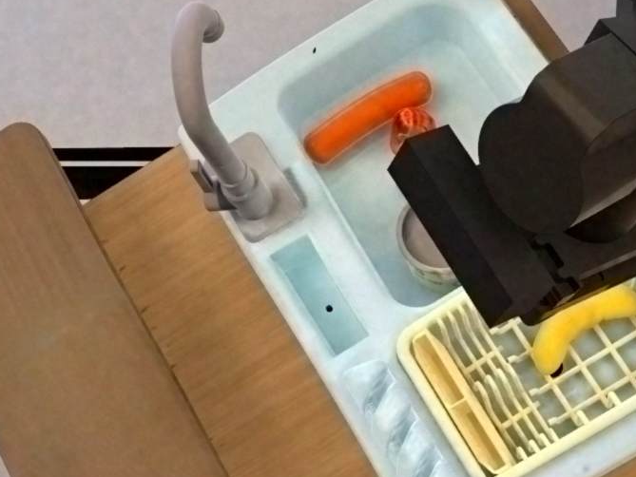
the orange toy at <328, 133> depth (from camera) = 0.949 meters
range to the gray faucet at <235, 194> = 0.857 meters
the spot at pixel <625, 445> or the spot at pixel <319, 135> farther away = the spot at pixel <319, 135>
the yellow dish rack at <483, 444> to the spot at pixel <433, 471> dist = 0.061 meters
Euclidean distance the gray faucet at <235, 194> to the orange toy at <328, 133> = 0.124 meters
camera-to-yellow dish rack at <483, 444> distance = 0.846 meters
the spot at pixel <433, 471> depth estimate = 0.800 meters
